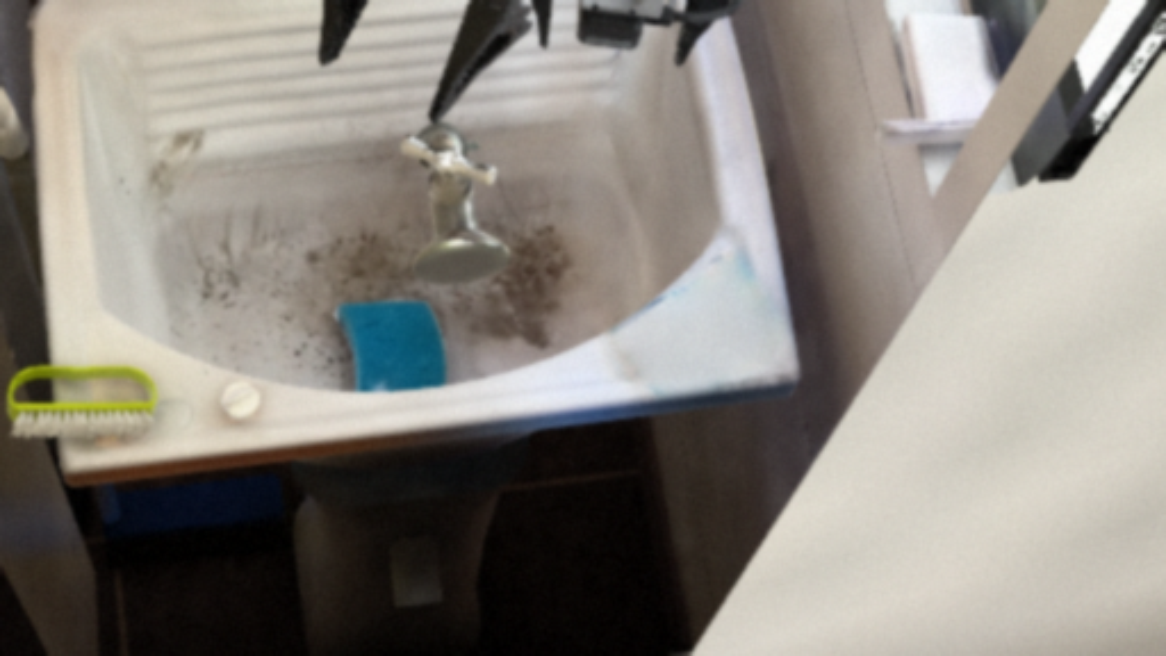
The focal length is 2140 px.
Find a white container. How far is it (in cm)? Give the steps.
Position in the image: (964, 78)
Endpoints: (938, 16), (938, 143)
Size in the image = 143 − 16 = 127 px
Actual size ≈ 8.6 cm
Distance from the camera = focal length × actual size / size in the image = 2140 × 8.6 / 127 = 144.9 cm
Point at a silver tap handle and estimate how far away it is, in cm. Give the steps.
Position in the image: (442, 160)
Endpoints: (401, 146), (496, 175)
Size in the image = √((496 − 401)² + (175 − 146)²) = 99 px
Actual size ≈ 5.6 cm
Distance from the camera = focal length × actual size / size in the image = 2140 × 5.6 / 99 = 121.1 cm
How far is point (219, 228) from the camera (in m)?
1.746
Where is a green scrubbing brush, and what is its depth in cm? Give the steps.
Position in the image: (89, 427)
Endpoints: (7, 403), (157, 403)
Size in the image = 157 − 7 = 150 px
Actual size ≈ 9.8 cm
Distance from the camera = focal length × actual size / size in the image = 2140 × 9.8 / 150 = 139.8 cm
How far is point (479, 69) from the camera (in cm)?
123.2
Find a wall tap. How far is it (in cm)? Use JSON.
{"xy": [445, 260], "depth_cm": 121.5}
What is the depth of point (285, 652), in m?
2.324
